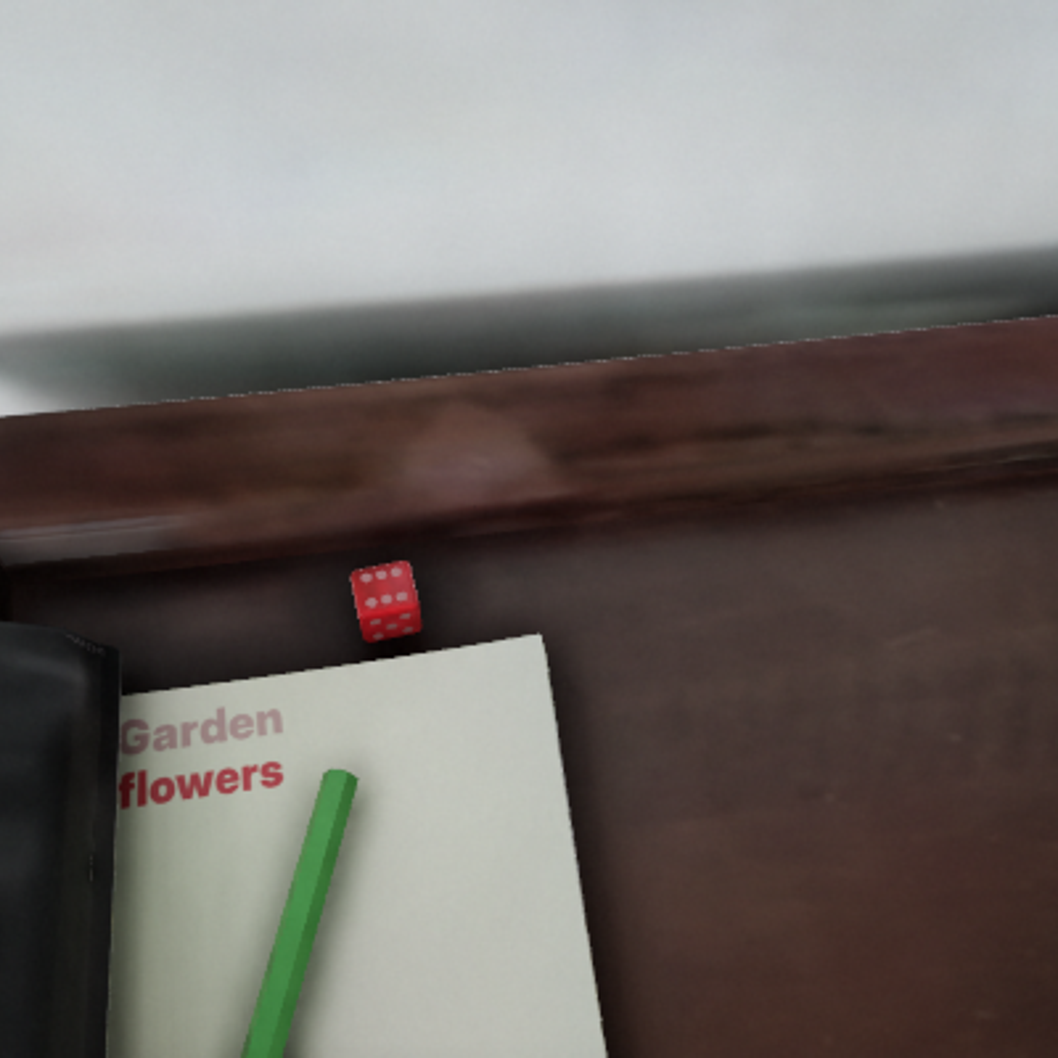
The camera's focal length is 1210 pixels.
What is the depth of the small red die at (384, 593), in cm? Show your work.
Actual span ≈ 1.7 cm
Opposite edges: (379, 566), (394, 637)
Apparent span = √((394 - 379)² + (637 - 566)²) = 73 px
Distance = focal length × actual span / apparent span = 1210 × 1.7 / 73 = 28.2 cm
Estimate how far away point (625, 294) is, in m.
0.342
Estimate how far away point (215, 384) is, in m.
0.348
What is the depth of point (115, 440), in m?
0.290
